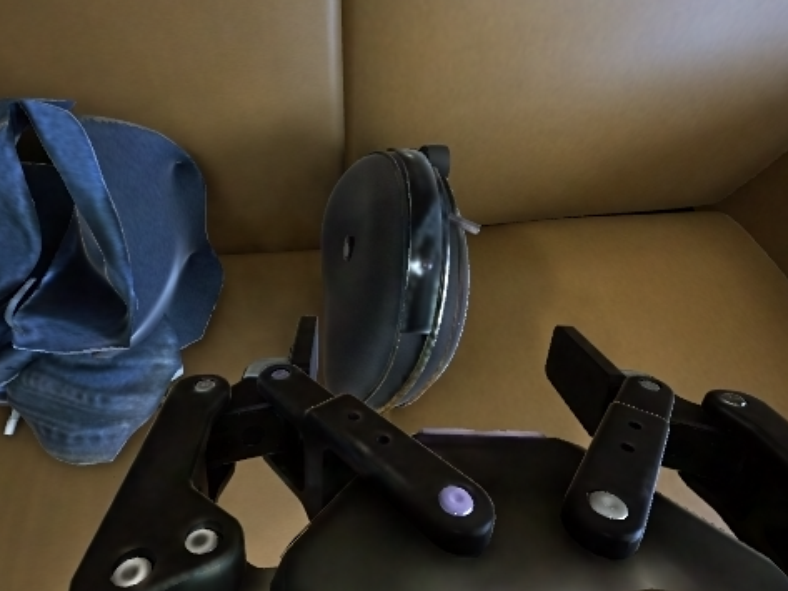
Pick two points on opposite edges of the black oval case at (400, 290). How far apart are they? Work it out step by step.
Physical size ≈ 23.3 cm
Edges: (400, 148), (400, 407)
Size in pixels = 407 - 148 = 259 px
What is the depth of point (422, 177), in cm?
32.9
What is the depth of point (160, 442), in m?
0.084
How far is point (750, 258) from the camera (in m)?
0.560
